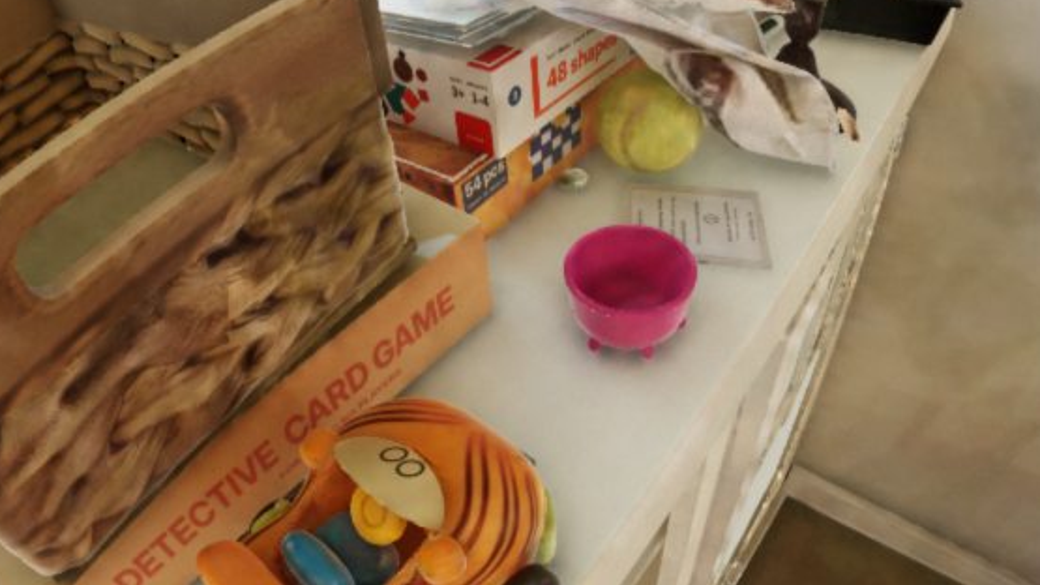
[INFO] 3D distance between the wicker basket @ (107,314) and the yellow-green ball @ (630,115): 283 mm.
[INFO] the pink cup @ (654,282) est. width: 53 mm.
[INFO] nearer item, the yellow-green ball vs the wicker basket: The wicker basket.
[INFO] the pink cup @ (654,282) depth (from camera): 348 mm.
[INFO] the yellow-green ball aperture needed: 58 mm.
